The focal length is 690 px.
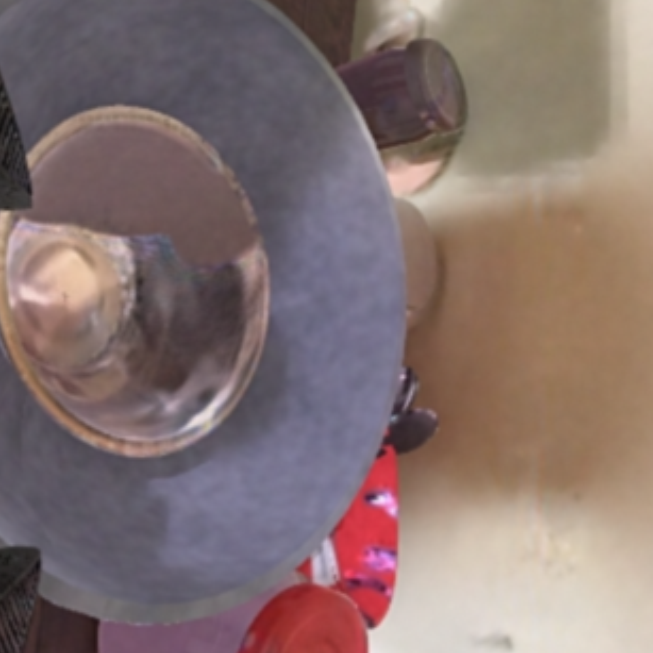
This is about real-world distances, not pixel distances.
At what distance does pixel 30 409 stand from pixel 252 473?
5.23 inches

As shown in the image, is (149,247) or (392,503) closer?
(149,247)

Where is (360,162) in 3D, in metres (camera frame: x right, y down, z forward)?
(0.022, -0.101, 0.417)

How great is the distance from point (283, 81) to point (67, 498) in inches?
10.57

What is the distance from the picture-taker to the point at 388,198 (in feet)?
1.375

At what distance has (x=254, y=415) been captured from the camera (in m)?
0.426

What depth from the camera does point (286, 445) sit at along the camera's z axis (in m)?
0.408

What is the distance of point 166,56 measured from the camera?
14.61 inches

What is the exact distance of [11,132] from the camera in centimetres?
15.2

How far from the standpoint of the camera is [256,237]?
40.5cm

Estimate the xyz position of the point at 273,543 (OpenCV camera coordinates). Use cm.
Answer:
(-2.6, 11.1, 34.1)

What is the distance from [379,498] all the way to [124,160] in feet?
0.947

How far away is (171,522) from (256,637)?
77 millimetres

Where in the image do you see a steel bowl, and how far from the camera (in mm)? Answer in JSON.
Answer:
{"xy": [179, 256], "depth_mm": 421}

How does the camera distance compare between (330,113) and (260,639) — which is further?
(330,113)

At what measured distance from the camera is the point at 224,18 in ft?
1.144

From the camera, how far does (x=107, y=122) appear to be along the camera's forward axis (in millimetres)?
323

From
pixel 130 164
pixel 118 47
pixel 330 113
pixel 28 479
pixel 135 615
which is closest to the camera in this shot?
pixel 135 615
